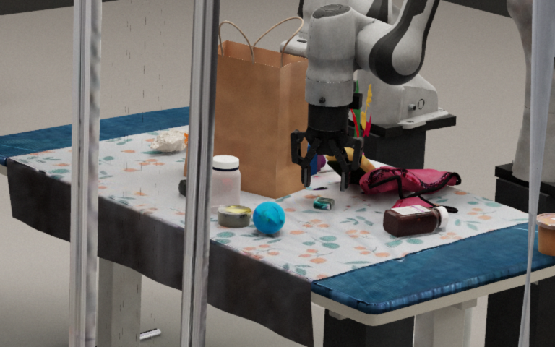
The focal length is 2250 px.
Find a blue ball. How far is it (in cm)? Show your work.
Position in the image: (272, 221)
Edges: (269, 200), (269, 234)
Apparent size = 234 - 200 = 34 px
True size: about 5.9 cm
Depth = focal length * true size / apparent size = 2250 * 5.9 / 34 = 390.4 cm
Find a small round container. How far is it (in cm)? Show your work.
Position in the image: (224, 212)
Edges: (217, 216), (251, 216)
Apparent size = 251 - 217 = 34 px
True size: about 6.1 cm
Depth = focal length * true size / apparent size = 2250 * 6.1 / 34 = 403.7 cm
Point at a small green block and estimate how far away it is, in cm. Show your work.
Position in the image: (320, 205)
Edges: (313, 202), (334, 205)
Apparent size = sqrt((334 - 313)^2 + (205 - 202)^2) = 21 px
True size: about 3.9 cm
Depth = focal length * true size / apparent size = 2250 * 3.9 / 21 = 417.9 cm
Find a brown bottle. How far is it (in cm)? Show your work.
Position in the image: (407, 226)
Edges: (383, 224), (440, 216)
Apparent size = sqrt((440 - 383)^2 + (224 - 216)^2) = 58 px
True size: about 10.8 cm
Depth = focal length * true size / apparent size = 2250 * 10.8 / 58 = 419.0 cm
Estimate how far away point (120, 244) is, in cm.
422.3
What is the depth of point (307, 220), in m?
4.137
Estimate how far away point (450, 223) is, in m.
4.156
